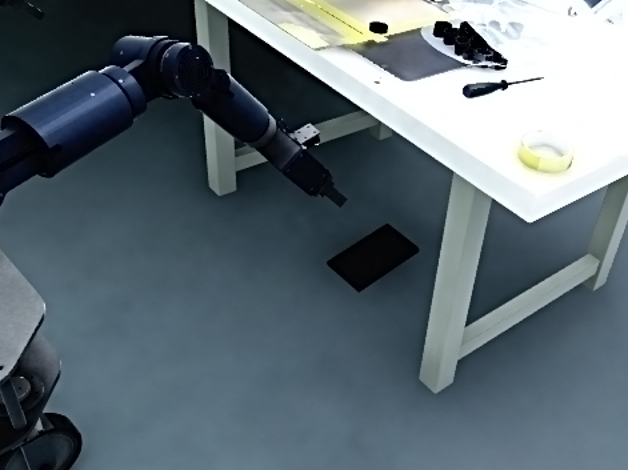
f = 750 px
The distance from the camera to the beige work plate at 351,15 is 1.52 metres.
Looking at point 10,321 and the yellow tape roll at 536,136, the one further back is point 10,321.
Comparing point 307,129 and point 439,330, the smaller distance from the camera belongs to point 307,129.
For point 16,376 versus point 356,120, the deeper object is point 356,120.
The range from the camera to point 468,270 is 1.51 metres.
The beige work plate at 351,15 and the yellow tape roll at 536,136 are 0.54 metres apart.
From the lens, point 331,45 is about 1.40 metres away.
